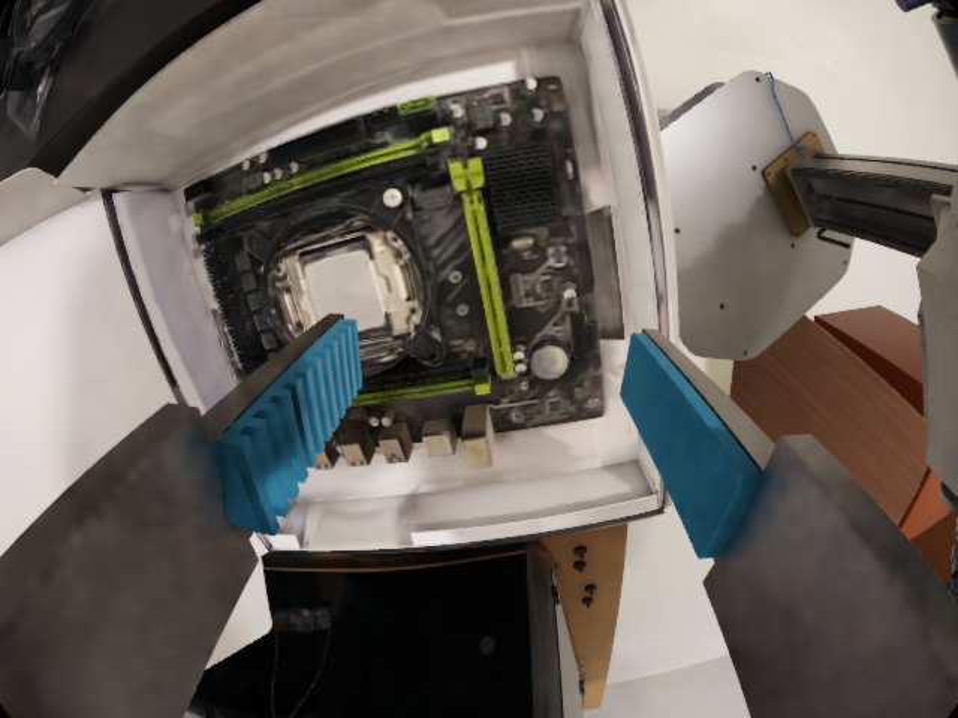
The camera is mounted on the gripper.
From the hand camera, give the black round cooler mounting bracket at pixel (267, 246)'s vertical offset from the gripper centerline. I need it in millimetres.
up by 14 millimetres
Looking at the image, how far left or right of the fingertips is the black round cooler mounting bracket at pixel (267, 246)?
[A] left by 114 millimetres
[B] right by 114 millimetres
A
Checking alignment with point (87, 275): does the arm go left or right?
[A] right
[B] left
B
Report the depth value at the black round cooler mounting bracket at pixel (267, 246).
[A] 124 millimetres
[B] 180 millimetres
[C] 85 millimetres
B
whats the distance gripper tips -> point (618, 2)
[A] 149 millimetres
[B] 278 millimetres
A
How deep is point (87, 275) relative to the fingertips, in the gripper's pointing direction?
[A] 87 millimetres
[B] 57 millimetres
B
From fingertips to point (508, 623), what's the distance?
[A] 100 millimetres
[B] 46 millimetres
[C] 220 millimetres
C
Using the camera on my hand, how far up or down is point (87, 275) from where I point (millimetres)?
up by 18 millimetres
